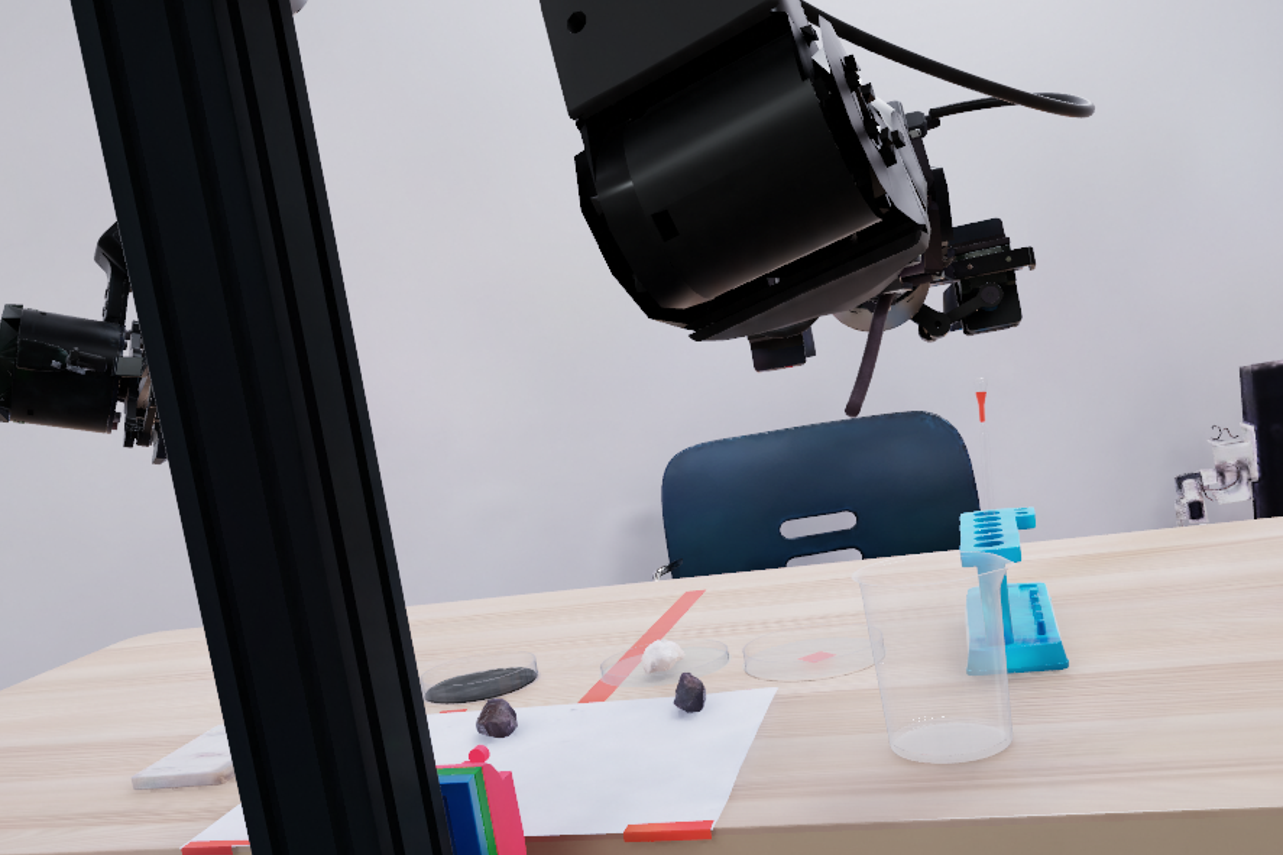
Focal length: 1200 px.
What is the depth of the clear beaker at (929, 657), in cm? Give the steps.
True size ≈ 6.4 cm
Opposite edges: (874, 657), (1004, 657)
Size in pixels = 1004 - 874 = 130 px
Distance = focal length × true size / size in pixels = 1200 × 6.4 / 130 = 59.1 cm
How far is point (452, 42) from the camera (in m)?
1.722
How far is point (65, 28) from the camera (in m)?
1.526
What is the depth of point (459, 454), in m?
1.765
